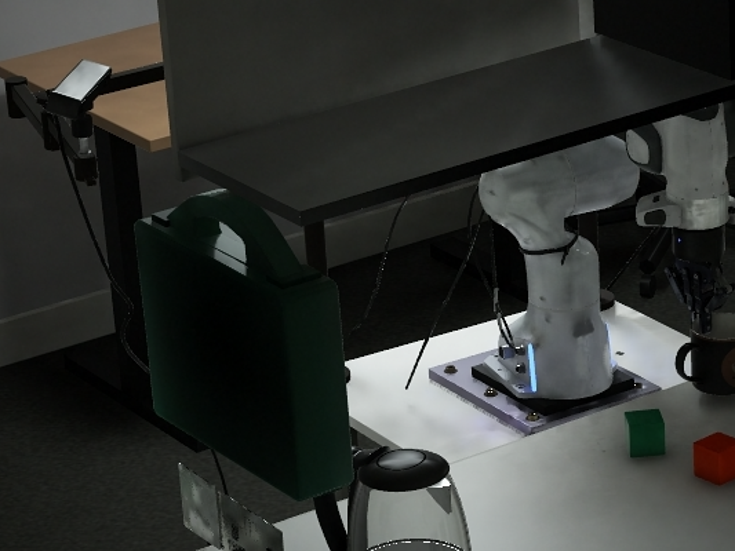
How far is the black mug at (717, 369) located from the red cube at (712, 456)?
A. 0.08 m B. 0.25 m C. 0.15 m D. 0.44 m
B
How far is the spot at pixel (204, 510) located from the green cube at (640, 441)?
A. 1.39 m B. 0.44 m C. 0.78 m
C
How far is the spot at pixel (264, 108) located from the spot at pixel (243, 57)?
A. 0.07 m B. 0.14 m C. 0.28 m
A
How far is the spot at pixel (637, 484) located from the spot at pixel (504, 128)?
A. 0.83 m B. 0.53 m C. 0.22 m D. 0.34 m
A
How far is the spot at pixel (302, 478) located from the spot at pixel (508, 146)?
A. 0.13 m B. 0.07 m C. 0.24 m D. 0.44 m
D
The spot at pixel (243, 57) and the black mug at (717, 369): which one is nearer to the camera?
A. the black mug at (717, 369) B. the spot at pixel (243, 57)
B
